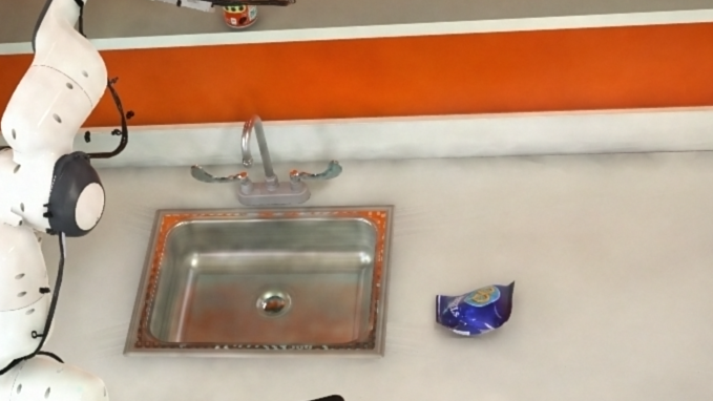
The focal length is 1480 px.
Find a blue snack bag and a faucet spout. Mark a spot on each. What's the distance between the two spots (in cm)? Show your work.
Blue snack bag: at (449, 311), depth ≈ 259.2 cm
Faucet spout: at (253, 119), depth ≈ 278.4 cm
Offset in the image plane ≈ 47.2 cm
Depth offset = 278.4 - 259.2 = 19.2 cm
Distance = sqrt(offset in the image plane^2 + depth offset^2) = sqrt(47.2^2 + 19.2^2) = 51.0 cm
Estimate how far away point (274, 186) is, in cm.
293.3
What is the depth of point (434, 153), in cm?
293.6
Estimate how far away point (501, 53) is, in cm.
275.0
